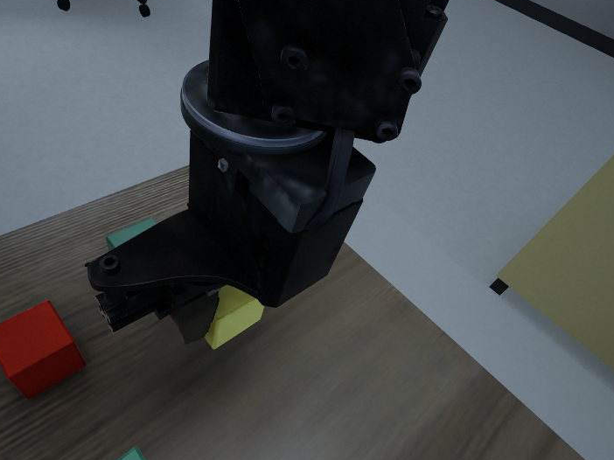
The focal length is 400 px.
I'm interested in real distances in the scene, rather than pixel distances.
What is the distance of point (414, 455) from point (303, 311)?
101 mm

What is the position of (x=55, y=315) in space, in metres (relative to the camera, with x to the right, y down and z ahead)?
(-0.124, 0.042, 0.192)

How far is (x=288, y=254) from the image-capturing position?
102mm

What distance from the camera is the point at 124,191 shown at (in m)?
0.292

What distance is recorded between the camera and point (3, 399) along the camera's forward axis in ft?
0.620

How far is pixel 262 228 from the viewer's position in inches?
4.03

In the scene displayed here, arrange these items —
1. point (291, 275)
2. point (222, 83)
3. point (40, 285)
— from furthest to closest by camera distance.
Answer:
point (40, 285), point (291, 275), point (222, 83)

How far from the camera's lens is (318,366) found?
9.20 inches

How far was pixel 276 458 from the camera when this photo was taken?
19.7cm

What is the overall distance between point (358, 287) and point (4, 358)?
201 millimetres

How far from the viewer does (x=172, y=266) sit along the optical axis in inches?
4.65

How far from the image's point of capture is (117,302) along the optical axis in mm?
123

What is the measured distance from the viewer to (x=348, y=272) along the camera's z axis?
0.285m

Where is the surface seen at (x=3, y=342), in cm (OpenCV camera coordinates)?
(-14.0, 5.2, 17.8)

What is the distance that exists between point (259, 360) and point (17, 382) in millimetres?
117

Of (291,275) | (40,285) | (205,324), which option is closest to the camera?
(291,275)

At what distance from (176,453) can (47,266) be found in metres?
0.139

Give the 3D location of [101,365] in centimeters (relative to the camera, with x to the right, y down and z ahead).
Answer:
(-11.0, 7.2, 20.9)

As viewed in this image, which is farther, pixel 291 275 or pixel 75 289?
pixel 75 289

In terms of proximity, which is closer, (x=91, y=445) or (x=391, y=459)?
(x=91, y=445)

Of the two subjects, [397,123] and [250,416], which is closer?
[397,123]

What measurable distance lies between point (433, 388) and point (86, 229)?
9.65 inches
